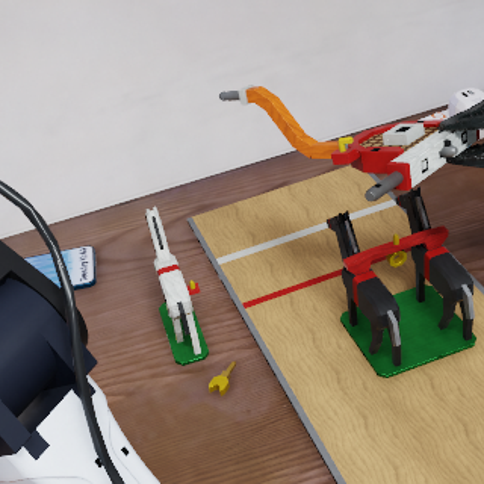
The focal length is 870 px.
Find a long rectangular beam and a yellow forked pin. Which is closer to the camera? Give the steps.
Long rectangular beam: at (406, 174), depth ≈ 63.9 cm
Yellow forked pin: at (224, 386), depth ≈ 89.1 cm
Depths: 63.9 < 89.1
Answer: long rectangular beam
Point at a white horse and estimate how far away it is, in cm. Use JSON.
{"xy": [177, 294], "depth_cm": 89.7}
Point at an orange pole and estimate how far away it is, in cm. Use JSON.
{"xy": [306, 144], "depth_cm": 76.0}
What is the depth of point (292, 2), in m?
1.116
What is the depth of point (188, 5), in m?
1.076
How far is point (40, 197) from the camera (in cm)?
115.4
